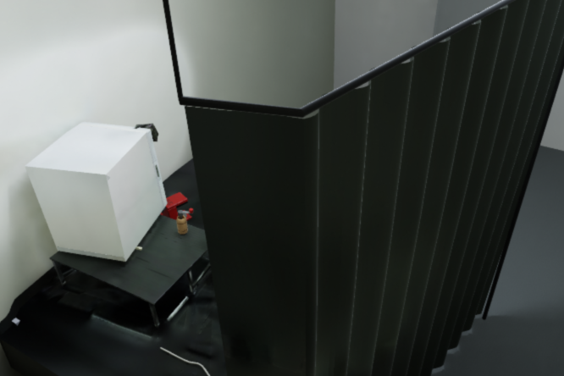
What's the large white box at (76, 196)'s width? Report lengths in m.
0.55 metres.
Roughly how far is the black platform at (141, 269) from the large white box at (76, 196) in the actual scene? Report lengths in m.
0.42 metres.
